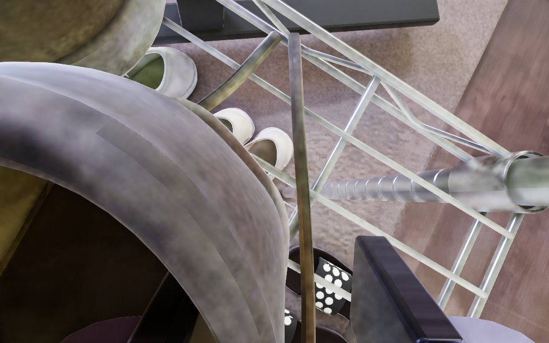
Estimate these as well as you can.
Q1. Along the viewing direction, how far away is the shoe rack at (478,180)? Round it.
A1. 0.17 metres.

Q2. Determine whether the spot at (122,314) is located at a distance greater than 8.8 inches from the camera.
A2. Nope.

